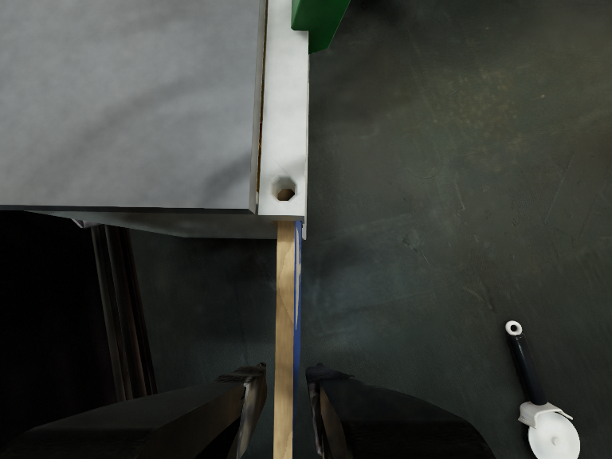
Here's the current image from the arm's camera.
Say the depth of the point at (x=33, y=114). ~68 mm
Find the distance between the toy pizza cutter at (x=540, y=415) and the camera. ~188 mm
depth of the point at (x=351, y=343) ~205 mm
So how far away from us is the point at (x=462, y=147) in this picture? ~229 mm
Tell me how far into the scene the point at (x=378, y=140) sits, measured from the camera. ~230 mm
